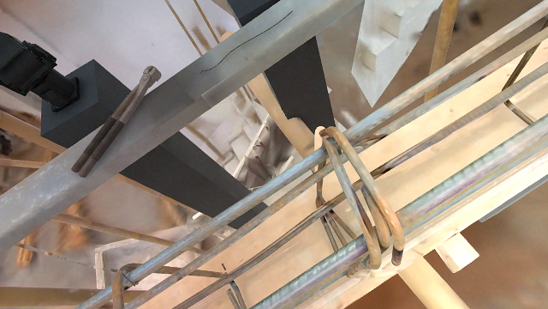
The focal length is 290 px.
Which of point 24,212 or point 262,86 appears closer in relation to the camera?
point 24,212

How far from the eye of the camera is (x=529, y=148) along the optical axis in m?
0.337

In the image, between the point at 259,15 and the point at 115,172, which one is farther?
the point at 259,15

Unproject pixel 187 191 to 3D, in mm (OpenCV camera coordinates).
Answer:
(-288, 125, 971)

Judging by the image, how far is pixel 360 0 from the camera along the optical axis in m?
0.519

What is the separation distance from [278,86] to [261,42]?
239 millimetres

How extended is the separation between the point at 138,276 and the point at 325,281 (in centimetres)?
20.6

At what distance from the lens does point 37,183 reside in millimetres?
524

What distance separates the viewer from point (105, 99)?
23.82 inches

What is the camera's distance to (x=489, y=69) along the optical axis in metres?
0.303

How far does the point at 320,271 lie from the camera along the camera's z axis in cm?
21.3

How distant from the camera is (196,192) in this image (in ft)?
3.271

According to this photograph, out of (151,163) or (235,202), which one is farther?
(235,202)

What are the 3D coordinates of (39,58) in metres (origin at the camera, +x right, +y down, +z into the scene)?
(-0.422, -0.172, 0.523)

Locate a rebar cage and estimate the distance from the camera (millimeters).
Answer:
(527, 145), 211 millimeters

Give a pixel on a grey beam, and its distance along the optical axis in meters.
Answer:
[189, 86], 0.513 meters

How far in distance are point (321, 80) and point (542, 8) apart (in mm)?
561

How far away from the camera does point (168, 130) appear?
51.3 centimetres

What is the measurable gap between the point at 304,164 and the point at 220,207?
3.160ft
